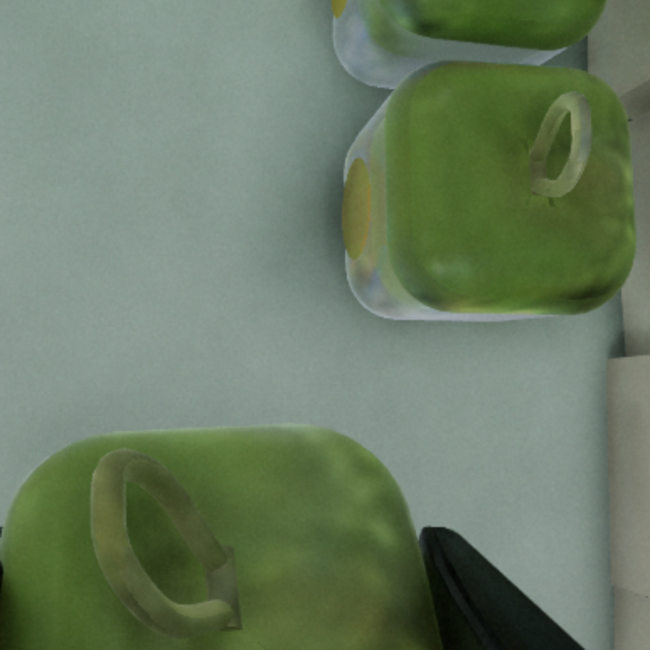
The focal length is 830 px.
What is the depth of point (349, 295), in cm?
18.1
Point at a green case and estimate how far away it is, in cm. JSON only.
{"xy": [519, 182], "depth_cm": 14.1}
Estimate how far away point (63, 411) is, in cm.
16.9
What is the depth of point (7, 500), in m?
0.165
